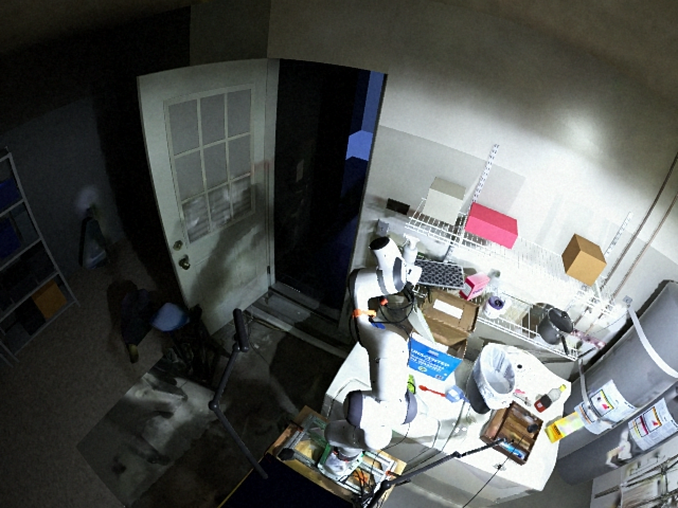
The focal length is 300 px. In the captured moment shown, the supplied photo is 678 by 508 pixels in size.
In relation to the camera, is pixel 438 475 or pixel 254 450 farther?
pixel 254 450

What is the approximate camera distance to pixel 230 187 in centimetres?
181.6

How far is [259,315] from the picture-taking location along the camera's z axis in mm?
2761

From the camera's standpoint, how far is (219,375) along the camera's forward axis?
7.313ft

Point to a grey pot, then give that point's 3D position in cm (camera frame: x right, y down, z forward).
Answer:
[542, 327], at (111.2, 40.2, 135.9)

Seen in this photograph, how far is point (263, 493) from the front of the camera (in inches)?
40.96

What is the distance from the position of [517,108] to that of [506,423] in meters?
1.56

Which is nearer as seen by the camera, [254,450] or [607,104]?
[607,104]

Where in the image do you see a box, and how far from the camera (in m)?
(451, 194), 1.347 m

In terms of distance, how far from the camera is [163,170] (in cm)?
136.5

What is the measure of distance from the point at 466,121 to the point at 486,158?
0.680 feet

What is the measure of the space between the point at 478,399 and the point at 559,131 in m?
1.35

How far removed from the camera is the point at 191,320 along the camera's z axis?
193.8cm

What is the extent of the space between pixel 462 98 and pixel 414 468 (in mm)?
2090

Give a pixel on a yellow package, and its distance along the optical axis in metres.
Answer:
(561,425), 1.145 metres

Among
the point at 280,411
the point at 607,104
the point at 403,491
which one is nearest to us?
the point at 607,104

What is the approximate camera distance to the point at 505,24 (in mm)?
914

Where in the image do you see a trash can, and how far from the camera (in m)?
[493,367], 1.409 m

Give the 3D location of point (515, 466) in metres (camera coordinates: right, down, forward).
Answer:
(0.919, 1.107, 1.114)

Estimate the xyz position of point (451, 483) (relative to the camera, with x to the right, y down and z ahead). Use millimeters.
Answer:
(696, 1414, 1400)

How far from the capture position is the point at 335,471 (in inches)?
43.02
